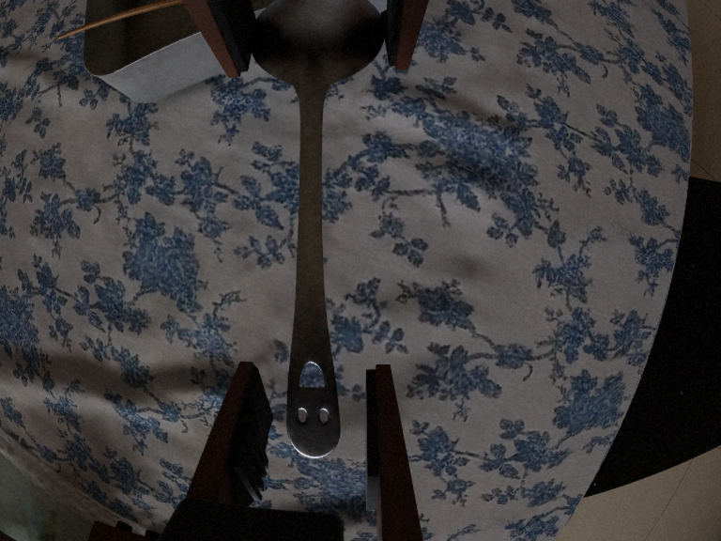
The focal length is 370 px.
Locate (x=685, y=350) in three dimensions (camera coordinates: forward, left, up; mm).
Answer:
(401, -485, -120)

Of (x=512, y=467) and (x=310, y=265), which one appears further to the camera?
(x=512, y=467)

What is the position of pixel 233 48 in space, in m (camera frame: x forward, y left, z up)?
(0.098, 0.039, 0.069)

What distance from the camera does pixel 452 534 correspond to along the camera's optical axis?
0.233 meters

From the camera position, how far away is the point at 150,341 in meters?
0.227

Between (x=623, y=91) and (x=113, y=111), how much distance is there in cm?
39.5

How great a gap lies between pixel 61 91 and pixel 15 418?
30.4 centimetres

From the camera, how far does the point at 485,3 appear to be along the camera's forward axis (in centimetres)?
21.9

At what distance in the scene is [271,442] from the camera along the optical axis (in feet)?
0.748

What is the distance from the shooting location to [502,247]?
0.225m

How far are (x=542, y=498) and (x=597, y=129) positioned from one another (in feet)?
0.931

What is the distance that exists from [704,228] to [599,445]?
0.422 m

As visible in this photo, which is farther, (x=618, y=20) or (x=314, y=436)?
(x=618, y=20)

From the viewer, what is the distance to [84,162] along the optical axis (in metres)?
0.223

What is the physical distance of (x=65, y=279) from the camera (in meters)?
0.227

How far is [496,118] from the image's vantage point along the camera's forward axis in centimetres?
22.2
